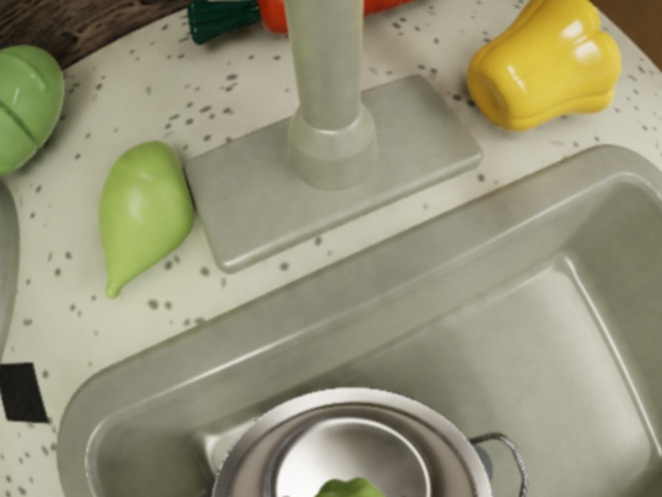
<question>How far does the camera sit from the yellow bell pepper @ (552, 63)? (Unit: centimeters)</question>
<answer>10.5</answer>
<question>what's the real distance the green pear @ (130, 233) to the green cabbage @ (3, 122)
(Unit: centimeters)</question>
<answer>8.2</answer>
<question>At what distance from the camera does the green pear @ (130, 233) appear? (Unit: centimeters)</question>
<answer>11.3</answer>
